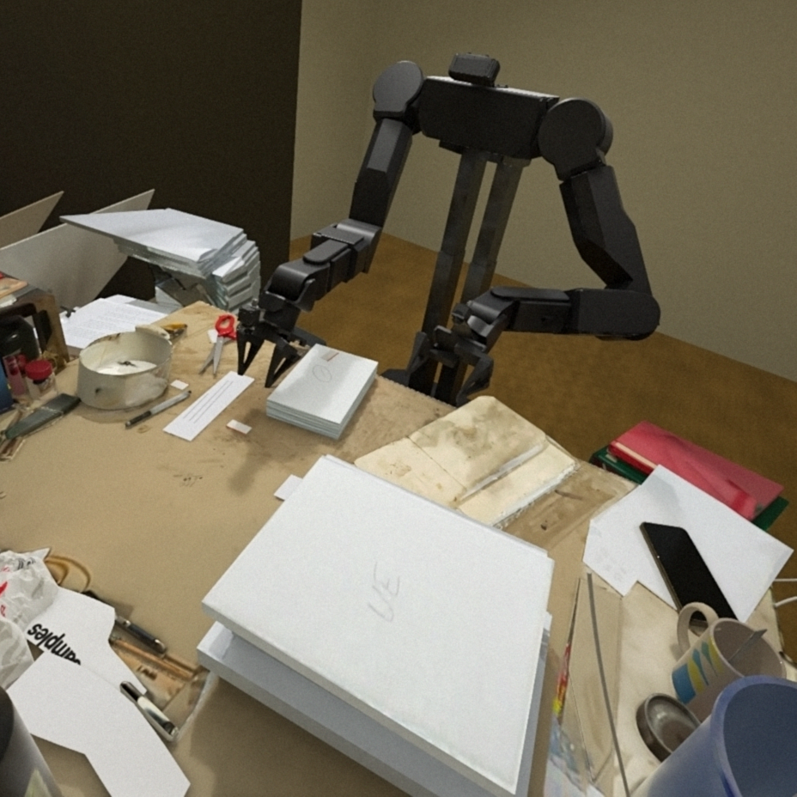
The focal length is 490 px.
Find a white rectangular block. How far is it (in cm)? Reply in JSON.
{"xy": [333, 590], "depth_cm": 45.0}
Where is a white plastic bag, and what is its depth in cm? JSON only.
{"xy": [3, 610], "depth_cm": 50.8}
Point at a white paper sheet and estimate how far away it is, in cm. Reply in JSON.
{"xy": [742, 557], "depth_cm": 74.6}
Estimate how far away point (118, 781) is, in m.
0.43
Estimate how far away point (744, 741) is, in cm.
44.1
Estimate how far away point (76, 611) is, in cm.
55.4
